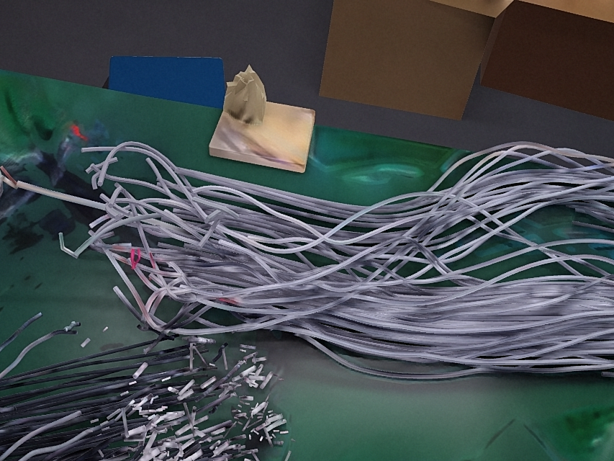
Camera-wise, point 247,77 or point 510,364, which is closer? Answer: Point 510,364
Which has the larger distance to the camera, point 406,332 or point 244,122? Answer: Point 244,122
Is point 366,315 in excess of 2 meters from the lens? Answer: No
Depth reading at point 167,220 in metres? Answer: 1.003 meters
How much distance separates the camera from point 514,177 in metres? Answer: 1.170 meters
